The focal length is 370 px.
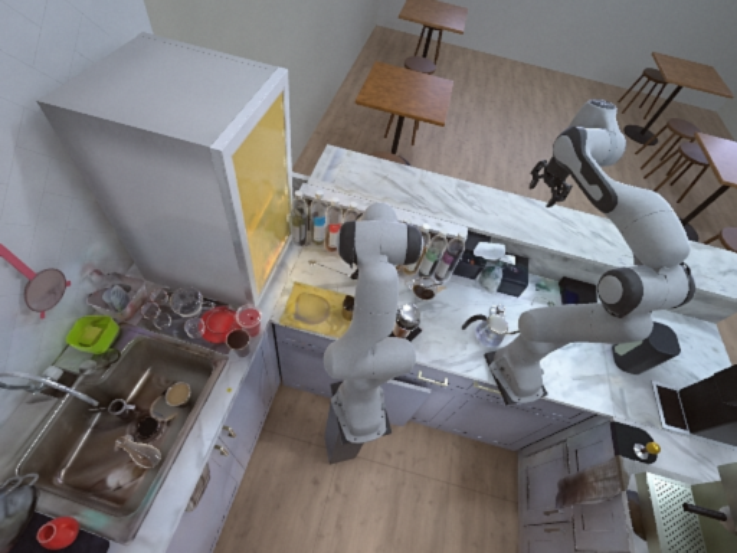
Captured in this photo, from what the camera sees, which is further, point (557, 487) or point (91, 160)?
point (557, 487)

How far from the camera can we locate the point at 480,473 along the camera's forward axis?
6.593 feet

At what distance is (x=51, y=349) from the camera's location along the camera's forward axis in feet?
4.02

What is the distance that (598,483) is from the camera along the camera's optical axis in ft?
4.53

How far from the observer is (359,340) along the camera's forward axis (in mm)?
946

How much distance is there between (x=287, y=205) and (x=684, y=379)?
1.79m

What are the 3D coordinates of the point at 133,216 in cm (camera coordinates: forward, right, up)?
(115.6, -72.9, 18.5)

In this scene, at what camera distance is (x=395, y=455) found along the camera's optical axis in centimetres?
200.2

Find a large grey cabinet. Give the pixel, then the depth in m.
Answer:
[170,118], 0.909 m

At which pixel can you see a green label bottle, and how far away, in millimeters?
(432, 249), 1509 millimeters

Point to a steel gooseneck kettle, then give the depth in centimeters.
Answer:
(497, 329), 144.9 centimeters

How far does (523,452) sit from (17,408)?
7.115ft

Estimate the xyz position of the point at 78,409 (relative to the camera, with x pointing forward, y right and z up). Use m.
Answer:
(1.252, -0.973, -0.447)

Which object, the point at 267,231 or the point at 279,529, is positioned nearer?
the point at 267,231

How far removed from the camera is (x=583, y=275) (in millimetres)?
1710

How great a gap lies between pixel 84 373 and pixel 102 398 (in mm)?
140

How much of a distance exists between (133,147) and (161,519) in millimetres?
1009

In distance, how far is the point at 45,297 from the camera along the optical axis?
3.652ft

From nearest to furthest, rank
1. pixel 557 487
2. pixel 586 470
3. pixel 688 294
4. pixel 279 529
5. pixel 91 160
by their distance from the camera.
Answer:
pixel 688 294
pixel 91 160
pixel 586 470
pixel 557 487
pixel 279 529

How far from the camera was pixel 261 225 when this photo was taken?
126.7cm
